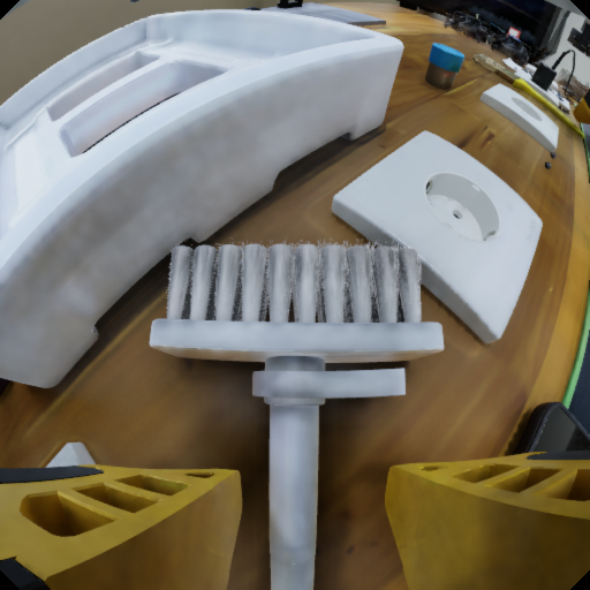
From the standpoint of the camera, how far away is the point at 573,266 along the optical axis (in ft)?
0.340

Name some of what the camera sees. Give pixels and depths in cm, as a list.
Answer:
- white socket plate (463, 239): 9.3 cm
- blue capped small bottle (441, 75): 16.0 cm
- yellow paint brush (489, 65): 22.0 cm
- white brush (199, 316): 6.9 cm
- white packaging tray (84, 236): 5.8 cm

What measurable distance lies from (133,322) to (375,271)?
8.7cm

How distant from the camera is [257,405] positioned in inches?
3.24

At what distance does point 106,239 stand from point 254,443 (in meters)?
0.075

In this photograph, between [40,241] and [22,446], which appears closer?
[40,241]

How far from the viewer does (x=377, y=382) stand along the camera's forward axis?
0.062 metres

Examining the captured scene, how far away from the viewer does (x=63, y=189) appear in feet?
0.156

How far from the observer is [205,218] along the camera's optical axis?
9.4cm

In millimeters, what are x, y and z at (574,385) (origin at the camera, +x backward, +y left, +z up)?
(-75, -126, -41)

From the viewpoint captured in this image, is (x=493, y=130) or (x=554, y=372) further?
(x=493, y=130)

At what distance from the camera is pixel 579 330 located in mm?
89

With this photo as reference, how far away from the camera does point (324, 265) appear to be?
0.074 metres

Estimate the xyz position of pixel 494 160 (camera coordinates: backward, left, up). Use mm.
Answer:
(-134, -131, 88)

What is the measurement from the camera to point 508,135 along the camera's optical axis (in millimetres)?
151

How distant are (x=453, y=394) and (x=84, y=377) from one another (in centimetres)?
13.8

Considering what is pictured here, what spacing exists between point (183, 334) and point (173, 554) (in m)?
0.048

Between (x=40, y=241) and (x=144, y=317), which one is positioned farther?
(x=144, y=317)
